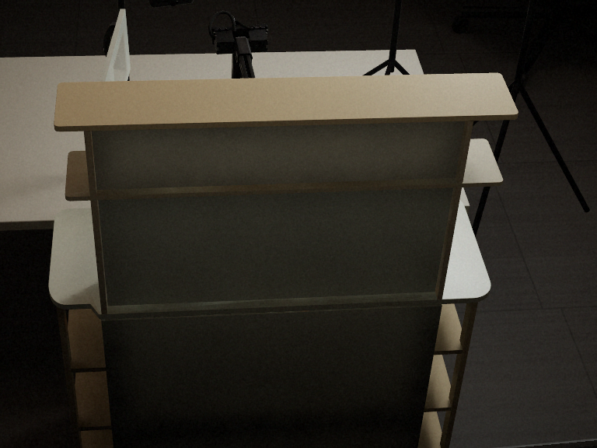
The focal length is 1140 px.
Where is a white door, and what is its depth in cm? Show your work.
Location: (111, 47)
Opposite edges: (103, 44), (128, 47)
Apparent span = √((128 - 103)² + (47 - 44)²) = 25 px
True span ≈ 4.6 cm
Distance from the camera = focal length × true span / apparent span = 1140 × 4.6 / 25 = 209.8 cm
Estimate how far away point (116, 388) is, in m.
2.10
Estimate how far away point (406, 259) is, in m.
2.00
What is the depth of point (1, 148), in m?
2.53
